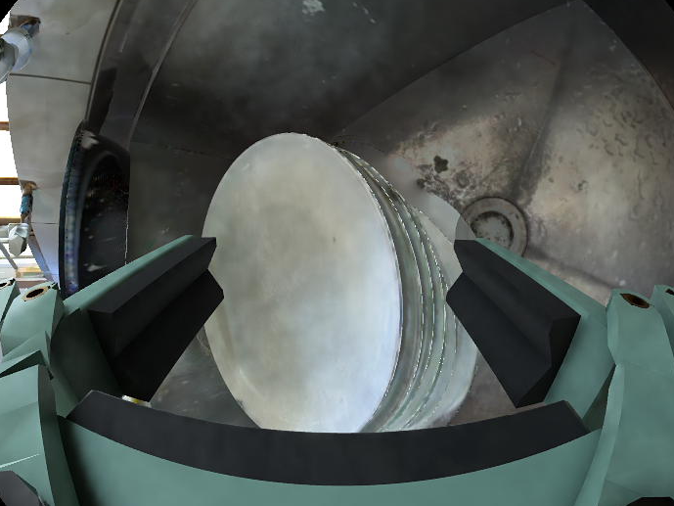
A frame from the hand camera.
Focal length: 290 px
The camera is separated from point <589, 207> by 23.0 cm.
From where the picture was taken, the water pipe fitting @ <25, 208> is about 29.8 cm away.
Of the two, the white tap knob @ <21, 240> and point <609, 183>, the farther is the white tap knob @ <21, 240>.
